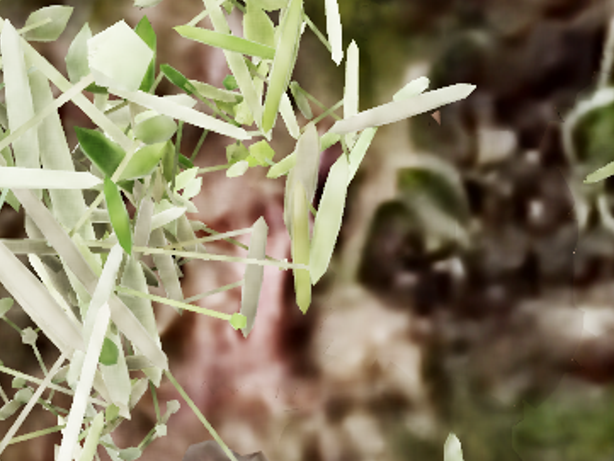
Would you say the grey plant pot at (223, 245) sits under 0.2 meters away from the camera?
A: No
B: Yes
Answer: B
Please determine how far apart point (577, 36) and the grey plant pot at (223, 245) are. A rough figure will do.
Answer: 0.07 meters
What's the difference between how far point (147, 429) is and how far point (143, 148) is from the camera?
A: 0.07 meters
B: 0.05 meters
Answer: A
Less than 0.22 meters between the lens and point (545, 341)?
A: No
B: Yes
Answer: B
How far away does point (577, 36) sit from the point where this was shot?
A: 0.29 meters
B: 0.42 meters
C: 0.14 meters
D: 0.20 meters
Answer: C
